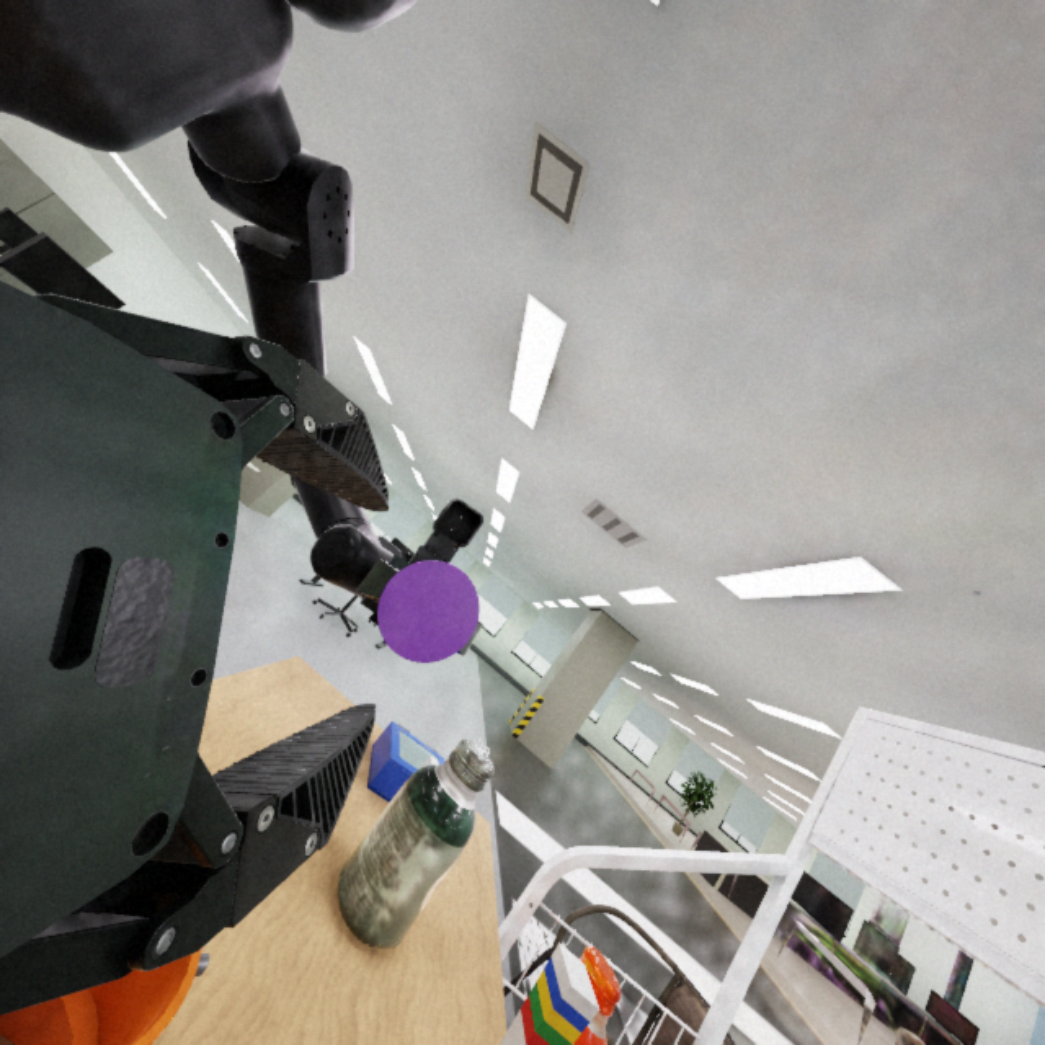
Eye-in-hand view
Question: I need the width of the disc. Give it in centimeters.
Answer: 6.2 cm

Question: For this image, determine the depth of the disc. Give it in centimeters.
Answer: 23.6 cm

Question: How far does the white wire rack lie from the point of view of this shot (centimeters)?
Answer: 46.4 cm

